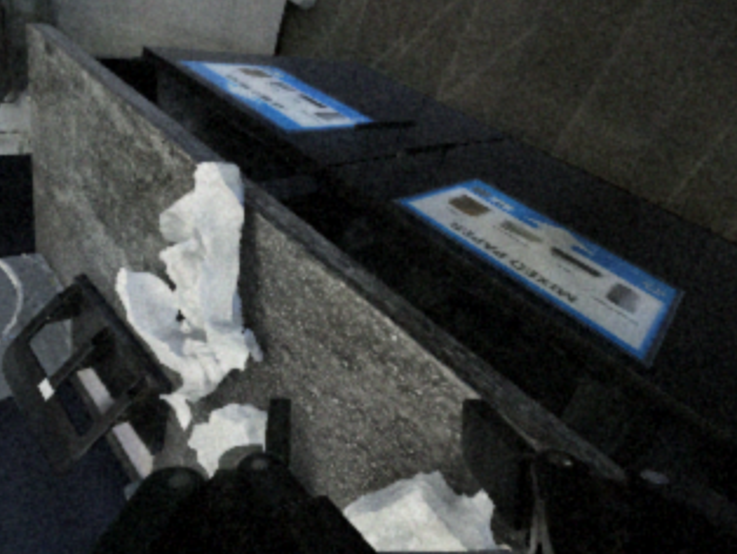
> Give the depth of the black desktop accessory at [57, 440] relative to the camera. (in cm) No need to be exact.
56 centimetres
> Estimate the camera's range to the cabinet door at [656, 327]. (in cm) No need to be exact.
52 centimetres
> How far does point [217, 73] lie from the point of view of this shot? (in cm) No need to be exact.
73 centimetres
